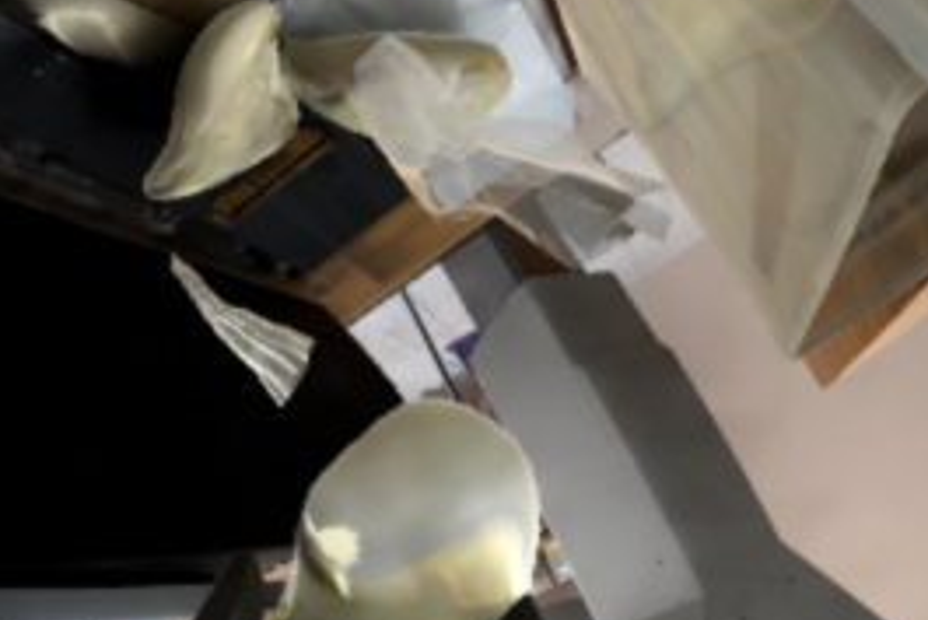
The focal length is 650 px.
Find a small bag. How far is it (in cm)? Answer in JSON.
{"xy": [414, 607], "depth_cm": 9.4}
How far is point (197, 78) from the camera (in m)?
0.188
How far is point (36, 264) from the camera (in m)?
0.215
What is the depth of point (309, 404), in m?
0.328
